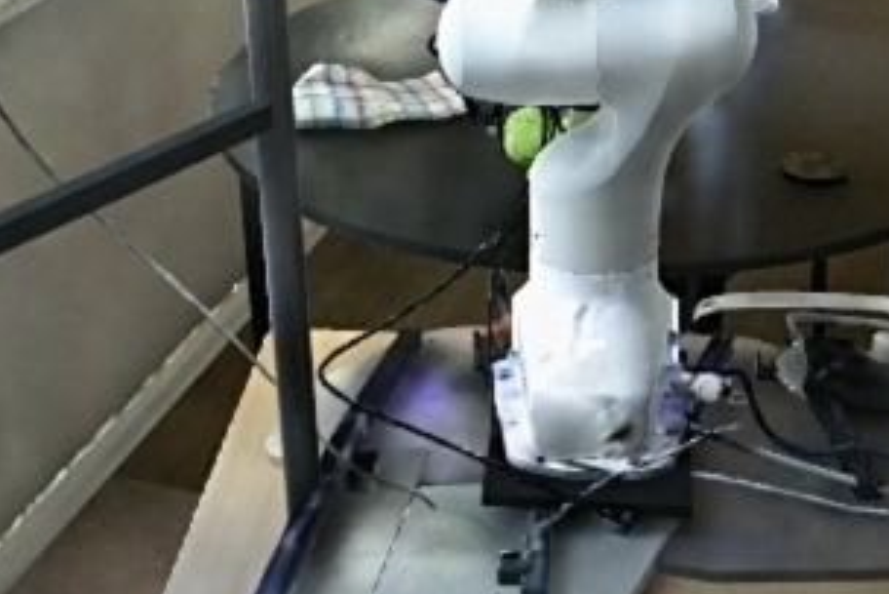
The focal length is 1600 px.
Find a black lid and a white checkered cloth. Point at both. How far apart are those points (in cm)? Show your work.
Black lid: pixel (831, 165), depth ≈ 182.8 cm
White checkered cloth: pixel (311, 95), depth ≈ 203.8 cm
Offset in the image plane ≈ 60.4 cm
Depth offset = 203.8 - 182.8 = 21.0 cm
Total distance = √(offset in the image plane² + depth offset²) = √(60.4² + 21.0²) = 63.9 cm
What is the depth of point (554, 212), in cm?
133.8
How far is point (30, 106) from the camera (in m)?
2.34
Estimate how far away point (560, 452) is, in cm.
133.9
